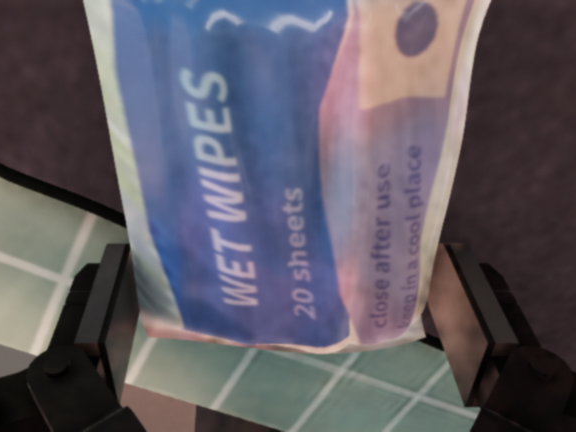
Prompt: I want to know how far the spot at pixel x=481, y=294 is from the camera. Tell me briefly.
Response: 0.132 metres, roughly.

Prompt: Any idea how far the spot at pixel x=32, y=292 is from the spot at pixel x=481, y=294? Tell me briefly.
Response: Around 0.155 metres, point to point.

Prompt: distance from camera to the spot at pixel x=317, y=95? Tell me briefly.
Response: Roughly 0.099 metres from the viewpoint.

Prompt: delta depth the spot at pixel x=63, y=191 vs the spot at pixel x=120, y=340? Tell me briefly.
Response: 0.044 metres farther.

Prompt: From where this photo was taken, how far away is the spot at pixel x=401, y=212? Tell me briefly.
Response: 0.117 metres from the camera.

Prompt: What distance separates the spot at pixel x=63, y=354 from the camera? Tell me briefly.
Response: Maybe 0.108 metres.

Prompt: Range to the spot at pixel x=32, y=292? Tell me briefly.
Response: It's roughly 0.199 metres from the lens.

